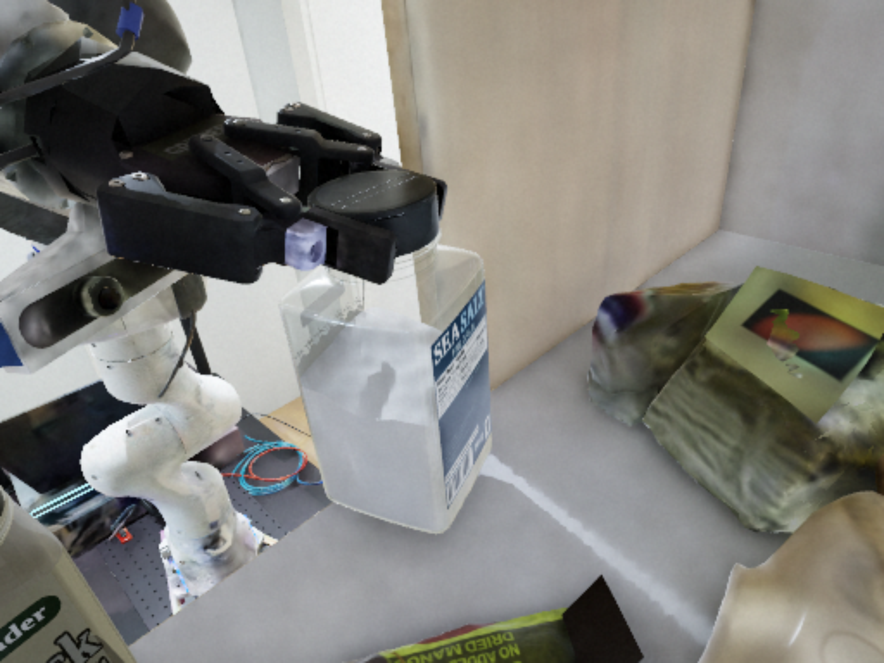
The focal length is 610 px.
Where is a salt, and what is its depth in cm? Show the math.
Pixel: (389, 458)
Edge pixels: (305, 416), (488, 370)
Size in pixels = √((488 - 305)² + (416 - 370)²) = 189 px
True size ≈ 9.4 cm
Distance from the camera = focal length · true size / size in pixels = 610 · 9.4 / 189 = 30.3 cm
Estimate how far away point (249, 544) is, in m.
1.156
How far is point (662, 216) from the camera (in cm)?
52.8
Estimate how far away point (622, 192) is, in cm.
46.8
